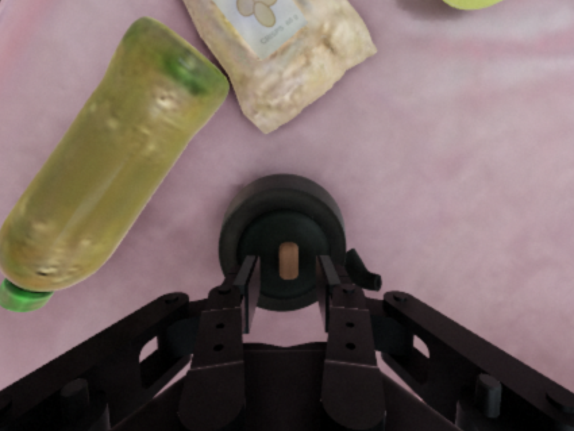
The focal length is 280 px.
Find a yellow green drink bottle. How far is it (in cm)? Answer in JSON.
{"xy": [116, 165], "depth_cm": 16.3}
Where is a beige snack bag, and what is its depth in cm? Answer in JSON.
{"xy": [253, 16], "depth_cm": 18.6}
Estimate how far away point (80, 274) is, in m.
0.186
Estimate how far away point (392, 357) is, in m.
0.101
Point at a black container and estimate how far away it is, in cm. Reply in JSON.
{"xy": [259, 193], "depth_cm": 17.7}
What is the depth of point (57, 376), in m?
0.067
